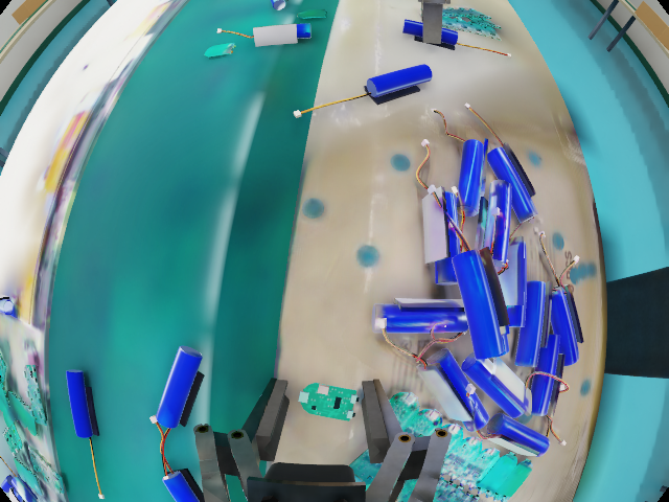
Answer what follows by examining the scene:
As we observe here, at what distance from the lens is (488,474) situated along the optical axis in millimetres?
154

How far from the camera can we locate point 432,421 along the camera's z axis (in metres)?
0.173

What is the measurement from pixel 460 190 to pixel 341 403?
18.2cm

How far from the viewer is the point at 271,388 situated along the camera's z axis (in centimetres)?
16.3

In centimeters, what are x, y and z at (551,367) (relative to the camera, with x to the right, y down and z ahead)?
(17.1, 9.2, 16.2)

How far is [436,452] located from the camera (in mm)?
95

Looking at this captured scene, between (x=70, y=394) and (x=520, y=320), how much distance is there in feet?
1.299

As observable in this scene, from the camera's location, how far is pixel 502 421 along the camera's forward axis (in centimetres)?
15.7

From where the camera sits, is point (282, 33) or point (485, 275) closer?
point (485, 275)

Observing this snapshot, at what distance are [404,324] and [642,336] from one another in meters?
0.416

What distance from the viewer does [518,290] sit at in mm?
174

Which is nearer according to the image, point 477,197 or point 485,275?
point 485,275

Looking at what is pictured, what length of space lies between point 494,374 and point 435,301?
0.226 ft

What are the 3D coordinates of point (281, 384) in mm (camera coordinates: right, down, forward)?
(-35, 88, 171)

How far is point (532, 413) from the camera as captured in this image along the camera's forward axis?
0.159m

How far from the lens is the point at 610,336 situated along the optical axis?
28.6 cm

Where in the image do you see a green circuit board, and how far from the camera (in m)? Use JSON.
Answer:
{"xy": [310, 402], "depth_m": 0.178}
